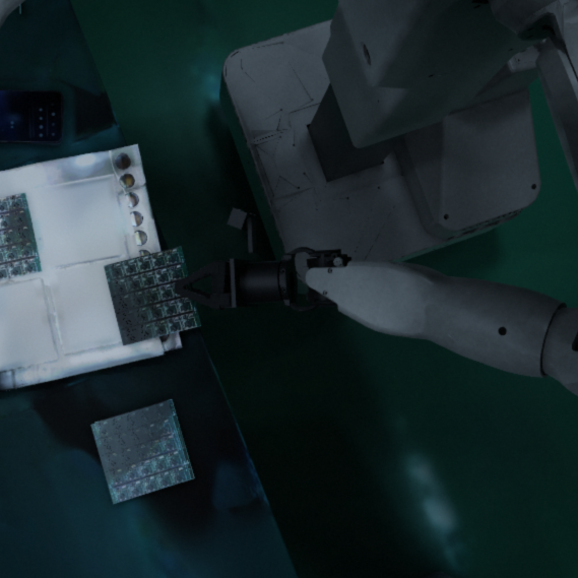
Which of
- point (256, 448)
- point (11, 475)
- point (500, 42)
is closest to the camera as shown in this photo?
point (500, 42)

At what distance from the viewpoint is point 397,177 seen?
2171 mm

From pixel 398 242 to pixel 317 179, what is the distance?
0.666ft

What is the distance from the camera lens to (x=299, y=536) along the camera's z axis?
234.0 centimetres

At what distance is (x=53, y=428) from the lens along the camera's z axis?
154.9cm

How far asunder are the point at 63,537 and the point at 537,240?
133.8 cm

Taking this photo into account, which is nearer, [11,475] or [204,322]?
[11,475]

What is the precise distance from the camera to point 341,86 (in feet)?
5.512

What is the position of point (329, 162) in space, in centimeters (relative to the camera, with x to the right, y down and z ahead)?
(7.7, -24.0, 206.3)

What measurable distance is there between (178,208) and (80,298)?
2.784 ft

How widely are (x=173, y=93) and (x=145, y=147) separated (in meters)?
0.135

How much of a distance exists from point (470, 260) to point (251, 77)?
0.652 m

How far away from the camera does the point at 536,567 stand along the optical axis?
2381 millimetres

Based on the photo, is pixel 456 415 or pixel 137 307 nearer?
pixel 137 307

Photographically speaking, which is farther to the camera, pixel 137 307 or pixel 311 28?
pixel 311 28

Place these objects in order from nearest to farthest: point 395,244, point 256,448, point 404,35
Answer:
point 404,35 < point 395,244 < point 256,448

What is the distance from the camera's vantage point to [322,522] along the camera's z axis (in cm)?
234.7

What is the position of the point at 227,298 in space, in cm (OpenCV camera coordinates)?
(-8.4, 1.2, 148.9)

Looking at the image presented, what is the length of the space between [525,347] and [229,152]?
1.223 metres

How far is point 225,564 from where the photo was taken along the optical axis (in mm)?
1555

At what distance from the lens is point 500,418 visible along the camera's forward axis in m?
2.402

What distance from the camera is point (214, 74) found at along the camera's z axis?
2.410 meters

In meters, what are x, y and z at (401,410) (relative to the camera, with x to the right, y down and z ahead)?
(0.244, 0.264, 2.384)
